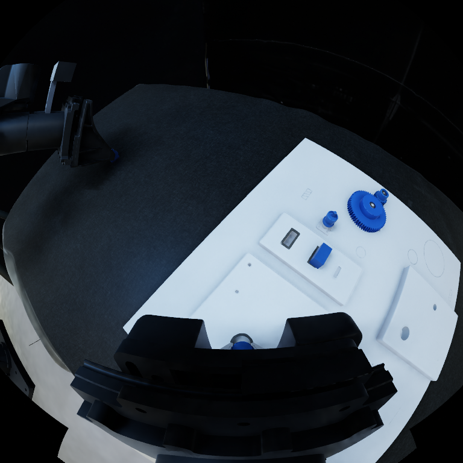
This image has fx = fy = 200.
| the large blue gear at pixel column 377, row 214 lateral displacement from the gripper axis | right by 17.5 centimetres |
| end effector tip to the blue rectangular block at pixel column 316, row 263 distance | 10.8 centimetres |
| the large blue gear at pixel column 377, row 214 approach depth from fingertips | 9.8 centimetres |
